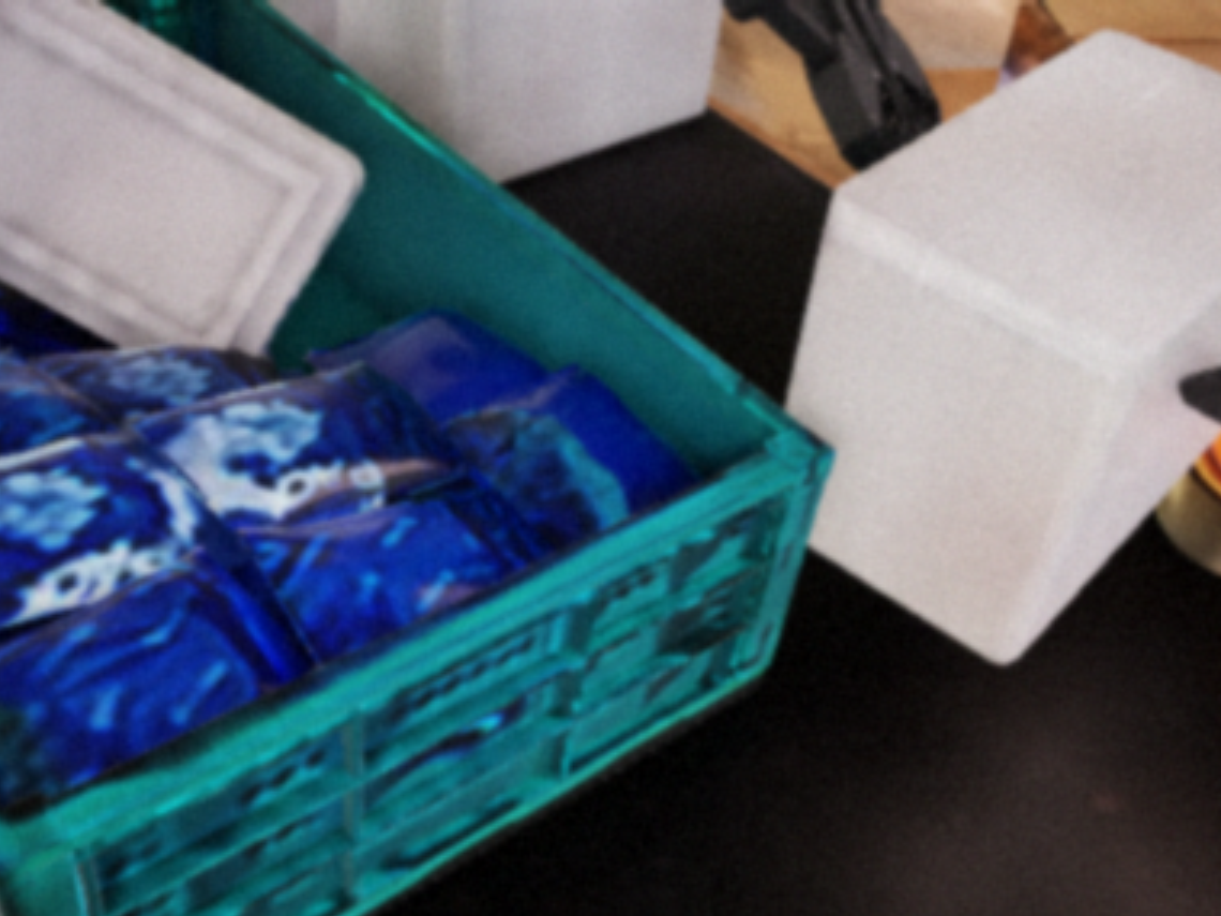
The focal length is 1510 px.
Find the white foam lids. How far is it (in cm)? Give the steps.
Location: (43, 155)
Endpoints: (8, 282), (144, 42)
Apparent span = √((144 − 8)² + (282 − 42)²) = 276 px
Real span ≈ 15.8 cm
Depth = focal length × real span ÷ apparent span = 1510 × 15.8 ÷ 276 = 86.4 cm
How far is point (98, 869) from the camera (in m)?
0.543
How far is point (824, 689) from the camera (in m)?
0.815
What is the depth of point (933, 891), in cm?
72.4
